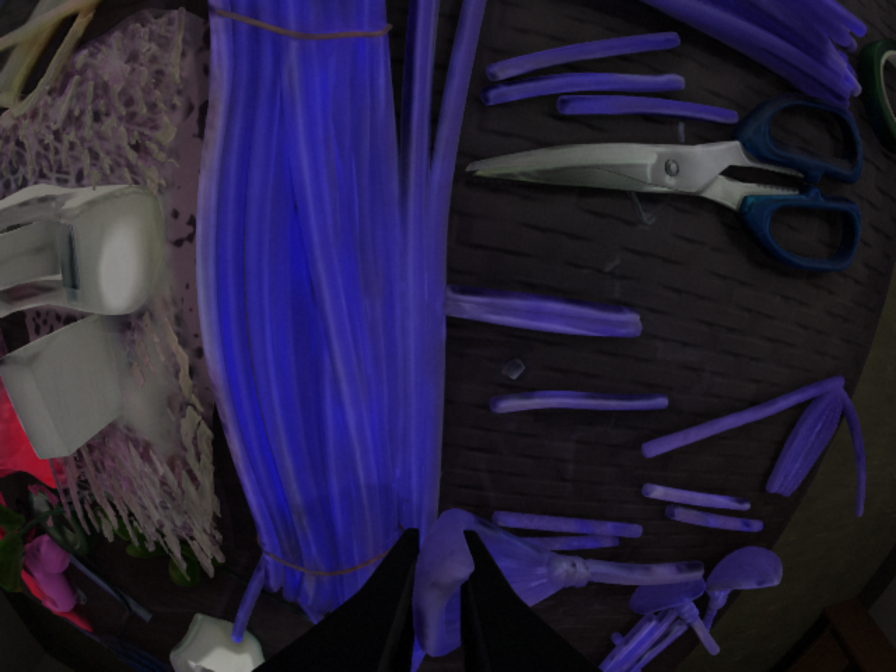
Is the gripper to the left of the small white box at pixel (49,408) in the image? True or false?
False.
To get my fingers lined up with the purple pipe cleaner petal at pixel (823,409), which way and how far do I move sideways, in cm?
Right by 19.3cm.
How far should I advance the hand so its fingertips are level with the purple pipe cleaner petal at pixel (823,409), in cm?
6.5cm.
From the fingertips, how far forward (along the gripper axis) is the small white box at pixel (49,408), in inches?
0.8in.
